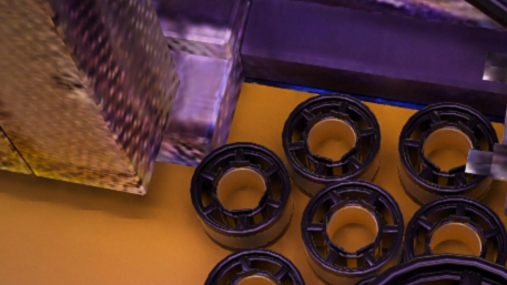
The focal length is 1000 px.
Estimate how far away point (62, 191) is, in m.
0.27
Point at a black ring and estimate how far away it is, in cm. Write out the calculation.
Position in the image: (356, 119)
Opposite edges: (284, 154), (380, 130)
Size in pixels = sqrt((380 - 284)**2 + (154 - 130)**2) = 99 px
Real size ~ 2.6 cm
Distance from the camera = focal length * real size / size in pixels = 1000 * 2.6 / 99 = 26.3 cm
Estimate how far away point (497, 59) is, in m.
0.18
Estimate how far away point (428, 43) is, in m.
0.27
